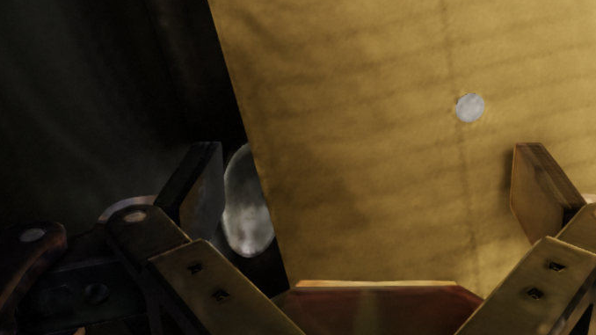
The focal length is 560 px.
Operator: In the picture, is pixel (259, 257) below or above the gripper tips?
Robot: below
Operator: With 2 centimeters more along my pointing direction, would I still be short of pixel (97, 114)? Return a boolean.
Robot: false
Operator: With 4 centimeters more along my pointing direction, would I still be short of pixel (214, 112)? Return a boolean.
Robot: true
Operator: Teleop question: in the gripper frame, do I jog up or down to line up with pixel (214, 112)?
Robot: down
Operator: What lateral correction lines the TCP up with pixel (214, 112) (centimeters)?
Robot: left by 7.1
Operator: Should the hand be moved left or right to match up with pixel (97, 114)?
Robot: left
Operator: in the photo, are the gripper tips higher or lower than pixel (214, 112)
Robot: lower
